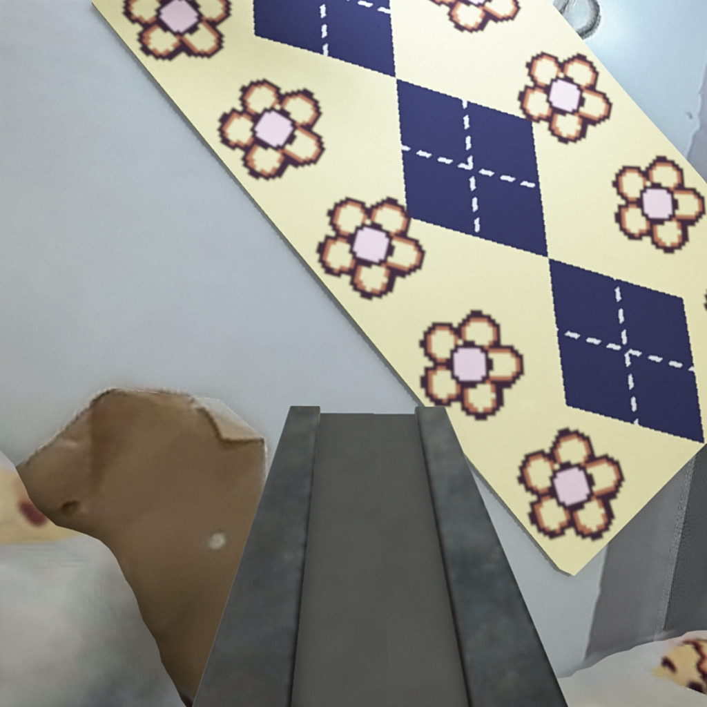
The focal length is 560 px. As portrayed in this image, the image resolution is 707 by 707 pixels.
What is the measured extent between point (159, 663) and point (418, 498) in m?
0.128

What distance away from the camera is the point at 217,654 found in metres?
0.045

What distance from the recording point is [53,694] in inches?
5.01

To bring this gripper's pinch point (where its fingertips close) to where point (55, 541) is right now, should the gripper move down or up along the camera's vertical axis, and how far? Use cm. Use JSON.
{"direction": "down", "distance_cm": 3.3}

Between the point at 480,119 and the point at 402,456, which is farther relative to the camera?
the point at 480,119

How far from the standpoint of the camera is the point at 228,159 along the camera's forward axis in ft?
0.589

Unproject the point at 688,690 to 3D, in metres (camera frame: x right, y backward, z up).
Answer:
(0.090, -0.149, -0.090)

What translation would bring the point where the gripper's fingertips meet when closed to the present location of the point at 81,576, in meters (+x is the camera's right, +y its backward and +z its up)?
(-0.071, -0.061, -0.039)

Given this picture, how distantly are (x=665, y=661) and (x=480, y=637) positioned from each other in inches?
6.27

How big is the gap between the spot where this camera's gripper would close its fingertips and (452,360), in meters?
0.103

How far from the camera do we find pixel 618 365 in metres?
0.184

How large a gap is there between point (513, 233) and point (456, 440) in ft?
0.435

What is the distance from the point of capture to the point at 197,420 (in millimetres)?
166

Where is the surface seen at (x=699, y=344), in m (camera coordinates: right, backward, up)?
(0.117, -0.189, 0.003)

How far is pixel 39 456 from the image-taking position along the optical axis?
6.29 inches

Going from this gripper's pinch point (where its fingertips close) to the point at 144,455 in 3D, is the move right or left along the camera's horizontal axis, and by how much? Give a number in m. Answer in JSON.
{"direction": "left", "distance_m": 0.063}

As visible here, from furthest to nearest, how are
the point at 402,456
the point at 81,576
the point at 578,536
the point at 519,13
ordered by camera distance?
1. the point at 519,13
2. the point at 578,536
3. the point at 81,576
4. the point at 402,456

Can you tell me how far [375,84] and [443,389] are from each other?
4.14 inches

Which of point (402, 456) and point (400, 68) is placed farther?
point (400, 68)

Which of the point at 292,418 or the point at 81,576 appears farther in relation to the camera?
the point at 81,576

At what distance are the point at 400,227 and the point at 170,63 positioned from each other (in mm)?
92

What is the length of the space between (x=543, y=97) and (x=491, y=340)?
8.9cm

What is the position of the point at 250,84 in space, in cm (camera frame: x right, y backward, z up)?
(-3.4, -18.4, 8.9)

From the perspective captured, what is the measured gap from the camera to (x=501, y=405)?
0.583 ft

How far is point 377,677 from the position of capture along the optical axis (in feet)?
0.144

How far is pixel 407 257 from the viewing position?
181mm

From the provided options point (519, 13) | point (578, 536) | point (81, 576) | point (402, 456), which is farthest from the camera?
point (519, 13)
